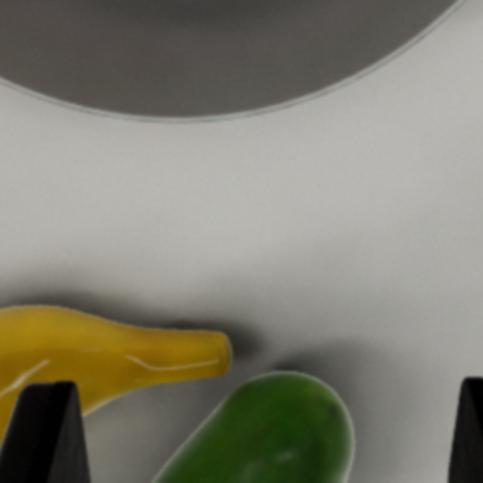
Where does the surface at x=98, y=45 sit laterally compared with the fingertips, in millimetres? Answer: left 29 mm
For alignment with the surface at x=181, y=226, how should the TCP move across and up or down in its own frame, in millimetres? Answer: left 19 mm, down 21 mm
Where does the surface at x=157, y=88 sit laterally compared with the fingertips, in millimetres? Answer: left 18 mm
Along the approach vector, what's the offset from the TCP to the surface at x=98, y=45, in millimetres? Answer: roughly 61 mm
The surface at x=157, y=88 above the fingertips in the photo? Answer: yes
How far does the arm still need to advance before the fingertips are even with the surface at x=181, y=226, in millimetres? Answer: roughly 82 mm
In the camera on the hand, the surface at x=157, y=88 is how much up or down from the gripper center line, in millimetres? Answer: up 26 mm
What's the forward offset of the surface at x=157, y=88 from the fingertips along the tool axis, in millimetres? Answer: roughly 49 mm
